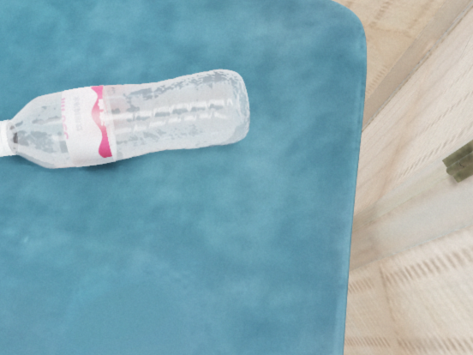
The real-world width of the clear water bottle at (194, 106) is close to 6 cm.
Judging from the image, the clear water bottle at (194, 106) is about 20 cm long.
